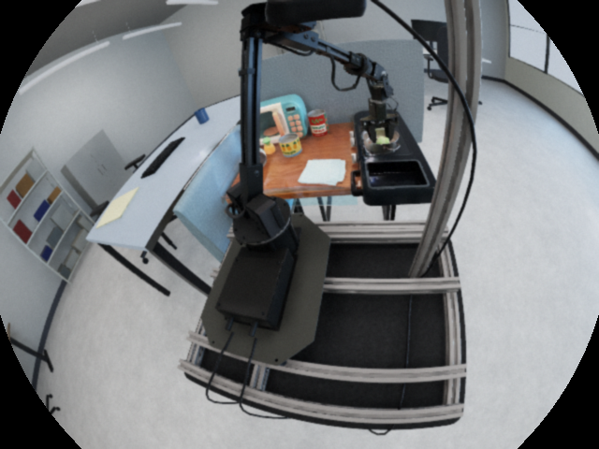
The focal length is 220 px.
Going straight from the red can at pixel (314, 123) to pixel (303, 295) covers 59.1 centimetres.
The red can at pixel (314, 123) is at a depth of 68.4 centimetres.
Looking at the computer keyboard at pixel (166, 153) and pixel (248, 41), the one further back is the computer keyboard at pixel (166, 153).
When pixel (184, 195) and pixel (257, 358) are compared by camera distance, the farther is pixel (184, 195).
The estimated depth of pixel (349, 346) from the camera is 29.5 centimetres.
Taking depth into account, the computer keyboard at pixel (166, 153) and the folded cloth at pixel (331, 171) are 98.1 centimetres apart.
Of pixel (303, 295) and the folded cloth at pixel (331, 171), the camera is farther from the folded cloth at pixel (331, 171).
